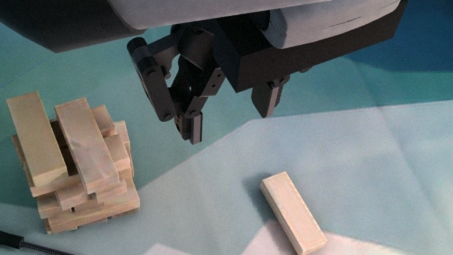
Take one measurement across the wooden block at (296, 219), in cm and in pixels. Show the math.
True size ≈ 7.7 cm
Endpoints: (271, 175), (314, 250)
Size in the image = √((314 − 271)² + (250 − 175)²) = 86 px
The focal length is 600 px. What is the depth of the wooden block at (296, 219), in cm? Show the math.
Distance = focal length × true size / size in the image = 600 × 7.7 / 86 = 53.7 cm
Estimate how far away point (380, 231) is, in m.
0.540
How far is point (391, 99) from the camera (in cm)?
63.0
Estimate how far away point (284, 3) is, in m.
0.173
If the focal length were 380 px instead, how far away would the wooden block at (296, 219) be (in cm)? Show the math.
Distance = focal length × true size / size in the image = 380 × 7.7 / 86 = 34.0 cm
